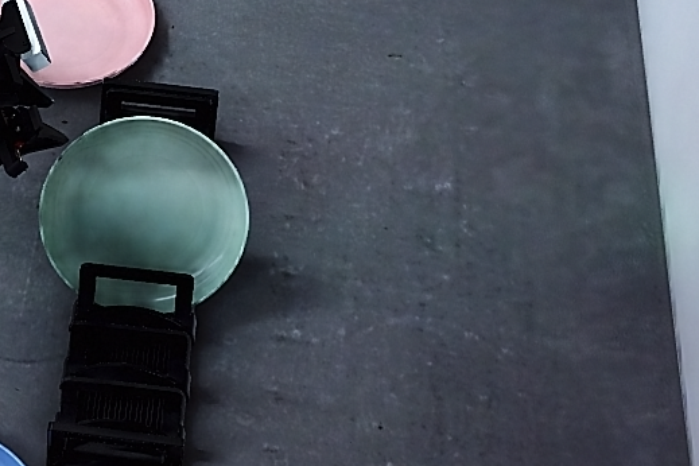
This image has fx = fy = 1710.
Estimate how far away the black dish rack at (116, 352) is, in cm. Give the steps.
Actual span ~ 11.8 cm
Opposite edges: (62, 367), (189, 382)
Span in the image = sqrt((189 - 62)**2 + (382 - 367)**2) = 128 px
Depth = focal length * actual span / span in the image = 1710 * 11.8 / 128 = 157.6 cm
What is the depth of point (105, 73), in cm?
182.4
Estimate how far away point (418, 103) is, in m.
1.828
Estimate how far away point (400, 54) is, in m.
1.873
